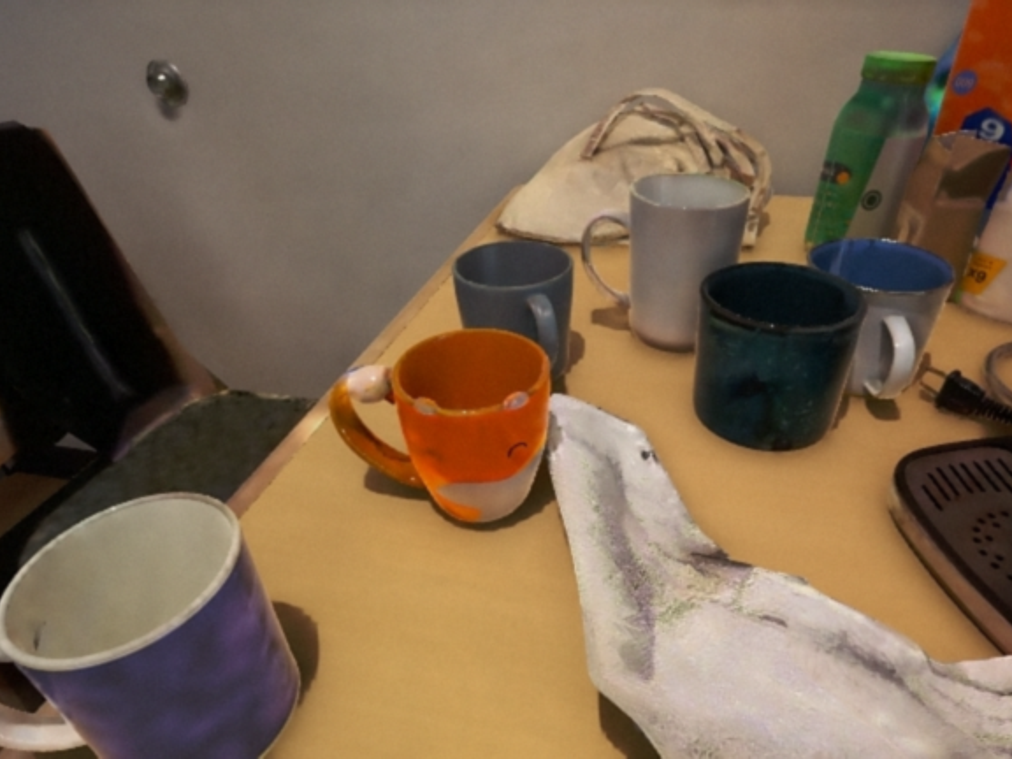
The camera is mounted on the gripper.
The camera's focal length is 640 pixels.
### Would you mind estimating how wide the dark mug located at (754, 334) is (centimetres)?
Roughly 9.5 cm

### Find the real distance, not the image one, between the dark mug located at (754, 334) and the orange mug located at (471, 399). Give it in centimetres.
Roughly 17.6 cm

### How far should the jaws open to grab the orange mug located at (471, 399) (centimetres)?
Roughly 12.0 cm

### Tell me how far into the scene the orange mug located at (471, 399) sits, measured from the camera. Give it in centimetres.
Roughly 40.1 cm

